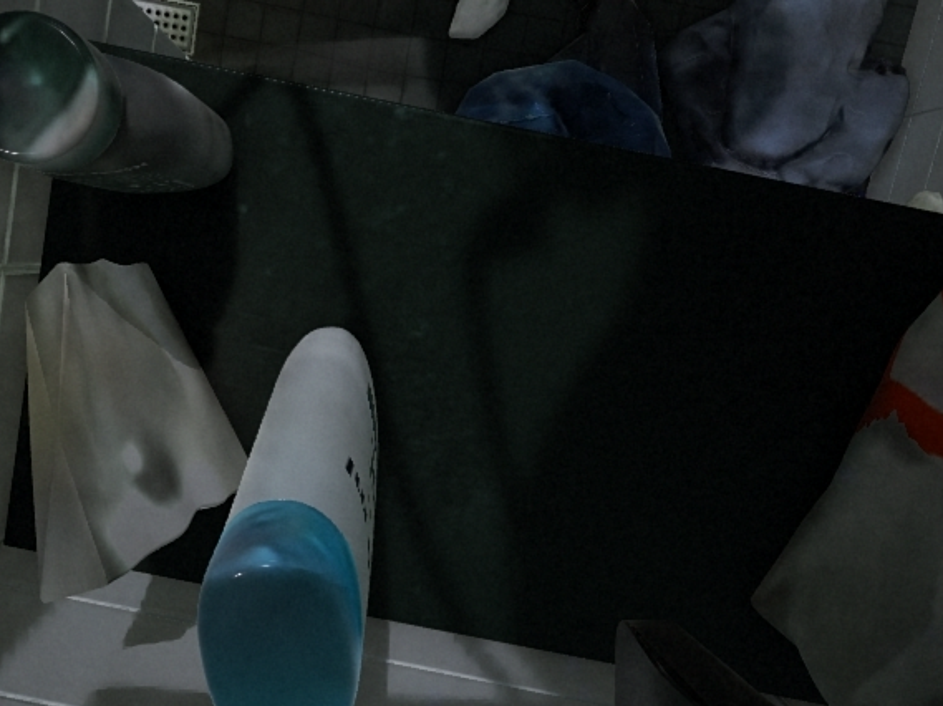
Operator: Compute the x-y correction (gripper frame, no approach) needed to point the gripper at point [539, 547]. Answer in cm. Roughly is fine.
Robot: right: 9 cm, down: 4 cm
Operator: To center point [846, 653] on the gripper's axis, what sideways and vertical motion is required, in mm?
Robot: right: 180 mm, down: 62 mm
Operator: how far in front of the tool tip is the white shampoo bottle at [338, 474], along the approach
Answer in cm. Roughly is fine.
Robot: about 7 cm
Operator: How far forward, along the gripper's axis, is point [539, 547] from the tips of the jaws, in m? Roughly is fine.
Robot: about 0.25 m
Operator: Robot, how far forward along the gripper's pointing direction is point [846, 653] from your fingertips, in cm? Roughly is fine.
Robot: about 19 cm
